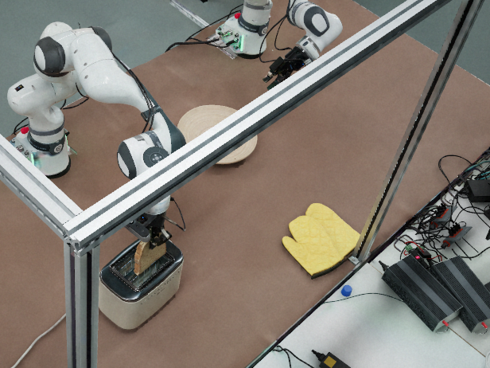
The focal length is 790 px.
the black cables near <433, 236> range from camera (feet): 9
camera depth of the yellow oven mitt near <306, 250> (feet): 9
